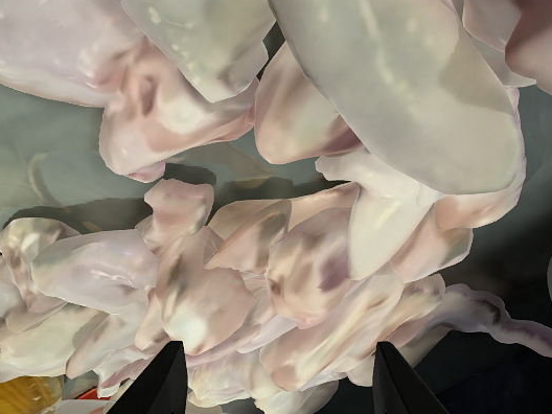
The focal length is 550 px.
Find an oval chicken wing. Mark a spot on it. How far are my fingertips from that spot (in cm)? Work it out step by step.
Where the fingertips would meet: pixel (280, 359), depth ~ 12.6 cm
Oval chicken wing: pixel (395, 63), depth ~ 12.6 cm
Ahead = object depth - fingertip depth = 12.6 - 12.6 = 0.0 cm
Right of the fingertips ~ 2.6 cm
Down from the fingertips ~ -6.8 cm
Straight-line distance = sqrt(ahead**2 + right**2 + down**2) = sqrt(0.0**2 + 2.6**2 + (-6.8)**2) = 7.3 cm
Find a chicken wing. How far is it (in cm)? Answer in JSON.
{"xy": [85, 269], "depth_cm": 25.5}
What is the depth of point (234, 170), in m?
0.268
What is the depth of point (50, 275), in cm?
25.2
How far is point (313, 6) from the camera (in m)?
0.125
